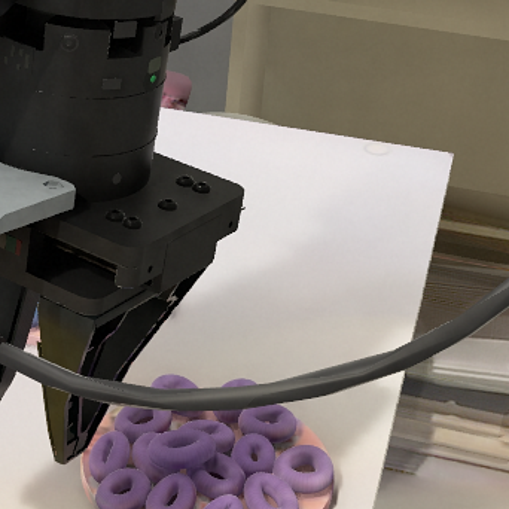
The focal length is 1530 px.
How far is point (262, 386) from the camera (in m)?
0.376
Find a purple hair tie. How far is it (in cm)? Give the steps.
Pixel: (325, 469)
Opposite edges: (272, 469), (333, 469)
Apparent size = 333 - 272 = 61 px
True size ~ 2.4 cm
Distance from the camera = focal length * true size / apparent size = 1530 * 2.4 / 61 = 60.2 cm
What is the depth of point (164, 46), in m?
0.448
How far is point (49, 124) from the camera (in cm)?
44.2
